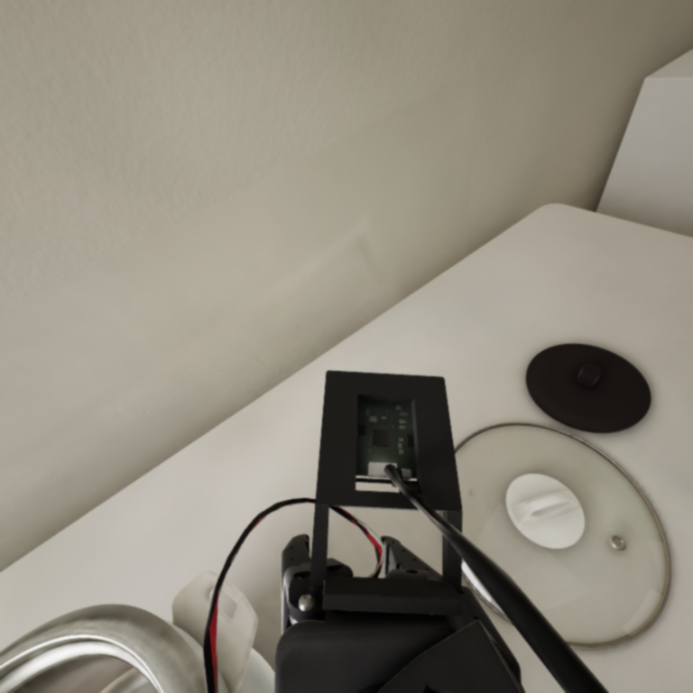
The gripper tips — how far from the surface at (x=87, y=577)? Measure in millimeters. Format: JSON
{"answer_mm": 418}

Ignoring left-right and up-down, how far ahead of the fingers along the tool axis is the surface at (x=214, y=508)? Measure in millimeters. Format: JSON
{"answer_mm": 229}

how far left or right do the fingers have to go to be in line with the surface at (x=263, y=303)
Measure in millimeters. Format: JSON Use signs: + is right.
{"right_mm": -126}

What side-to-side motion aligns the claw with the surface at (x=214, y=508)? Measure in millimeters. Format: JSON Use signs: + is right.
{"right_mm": -174}

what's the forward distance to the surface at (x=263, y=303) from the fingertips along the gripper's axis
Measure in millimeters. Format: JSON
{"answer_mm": 253}

